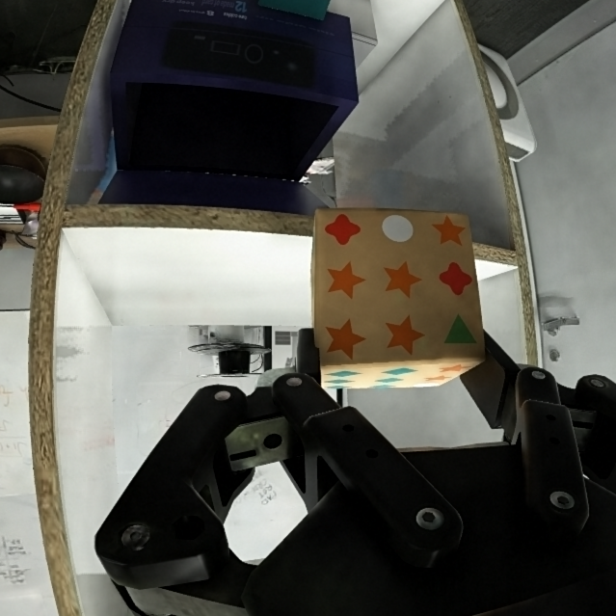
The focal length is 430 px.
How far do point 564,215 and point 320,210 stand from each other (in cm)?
145.4

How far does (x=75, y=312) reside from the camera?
229 millimetres

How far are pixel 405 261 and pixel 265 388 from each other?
64 mm

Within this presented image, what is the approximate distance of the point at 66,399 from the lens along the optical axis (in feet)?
0.642

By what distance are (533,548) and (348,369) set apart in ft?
0.279

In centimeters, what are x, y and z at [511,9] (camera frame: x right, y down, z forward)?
(63.8, -100.9, 107.5)

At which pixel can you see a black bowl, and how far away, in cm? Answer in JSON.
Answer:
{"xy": [4, 170], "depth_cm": 70.2}

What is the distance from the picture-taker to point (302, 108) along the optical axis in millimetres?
386

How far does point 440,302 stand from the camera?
0.140m

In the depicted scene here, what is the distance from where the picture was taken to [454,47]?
0.345 m

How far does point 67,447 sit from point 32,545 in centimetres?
119.8

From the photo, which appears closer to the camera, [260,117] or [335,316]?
[335,316]

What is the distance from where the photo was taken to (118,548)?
0.059m

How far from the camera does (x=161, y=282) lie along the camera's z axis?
297mm

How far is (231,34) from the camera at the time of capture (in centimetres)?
27.3

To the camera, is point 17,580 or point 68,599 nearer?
point 68,599

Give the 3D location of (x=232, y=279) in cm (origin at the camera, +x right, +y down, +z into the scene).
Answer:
(-5.3, -2.1, 30.2)

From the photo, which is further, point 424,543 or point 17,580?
point 17,580

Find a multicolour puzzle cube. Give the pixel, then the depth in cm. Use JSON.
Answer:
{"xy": [424, 293], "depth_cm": 14.0}
